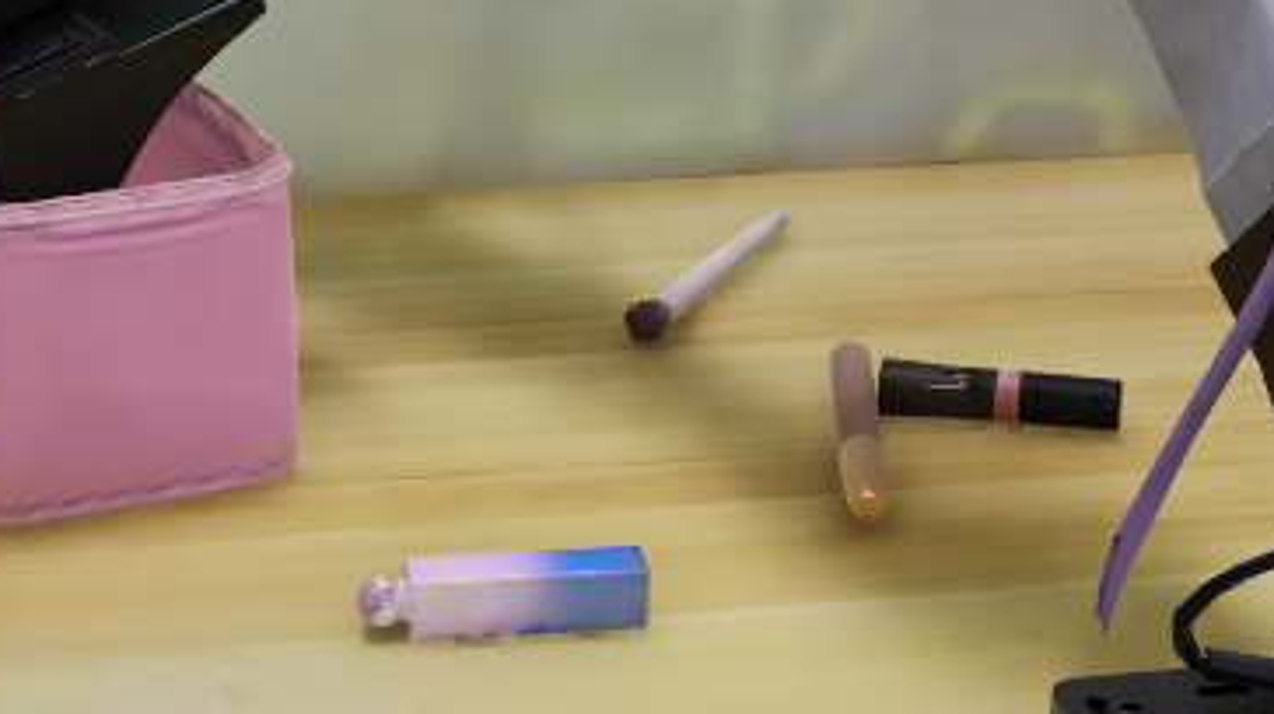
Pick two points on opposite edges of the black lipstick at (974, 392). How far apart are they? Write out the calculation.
Actual size ≈ 7.9 cm
Edge pixels: (879, 386), (1123, 403)
Size in the image = √((1123 − 879)² + (403 − 386)²) = 245 px
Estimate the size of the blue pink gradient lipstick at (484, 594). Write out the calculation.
Actual size ≈ 8.3 cm
Edge pixels: (357, 602), (650, 585)
Size in the image = √((650 − 357)² + (602 − 585)²) = 293 px
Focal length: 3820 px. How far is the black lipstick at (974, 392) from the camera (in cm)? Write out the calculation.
Distance = focal length × actual size / size in the image = 3820 × 7.9 / 245 = 123.2 cm
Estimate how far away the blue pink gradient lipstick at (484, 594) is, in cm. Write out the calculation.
Distance = focal length × actual size / size in the image = 3820 × 8.3 / 293 = 108.2 cm
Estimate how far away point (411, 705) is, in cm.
103.8
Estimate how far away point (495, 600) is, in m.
1.07
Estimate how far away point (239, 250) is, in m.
1.16
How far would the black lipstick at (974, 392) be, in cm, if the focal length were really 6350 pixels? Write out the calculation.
Distance = focal length × actual size / size in the image = 6350 × 7.9 / 245 = 204.8 cm
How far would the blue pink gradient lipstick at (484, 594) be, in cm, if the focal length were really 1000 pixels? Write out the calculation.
Distance = focal length × actual size / size in the image = 1000 × 8.3 / 293 = 28.3 cm
